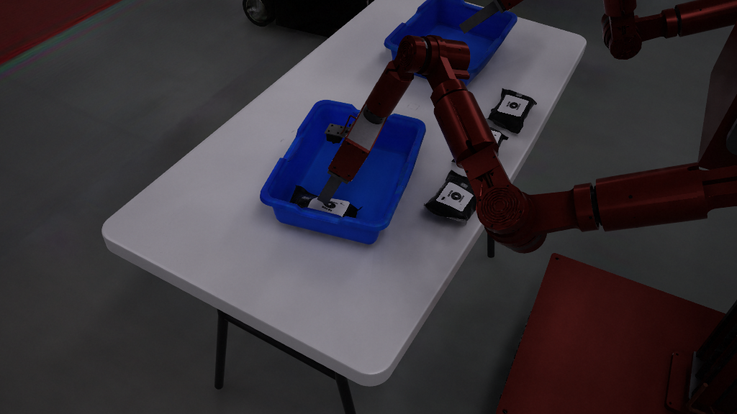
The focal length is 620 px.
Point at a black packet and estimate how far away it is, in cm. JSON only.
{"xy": [503, 116], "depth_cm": 137.1}
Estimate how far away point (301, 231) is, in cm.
113.9
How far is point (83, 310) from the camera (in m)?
1.902
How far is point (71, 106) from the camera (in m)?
2.624
